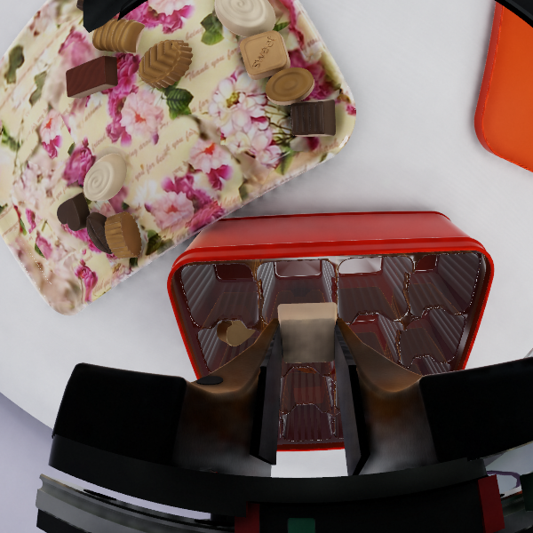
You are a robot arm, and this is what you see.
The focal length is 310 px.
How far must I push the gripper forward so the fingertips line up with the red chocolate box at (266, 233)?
2.0 inches.
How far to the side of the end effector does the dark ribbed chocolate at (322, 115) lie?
Right: 0.4 inches.
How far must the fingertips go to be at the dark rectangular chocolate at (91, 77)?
7.7 inches.
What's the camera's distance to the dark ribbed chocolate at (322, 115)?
5.9 inches.
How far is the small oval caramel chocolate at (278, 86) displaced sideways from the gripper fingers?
Left: 0.5 inches.
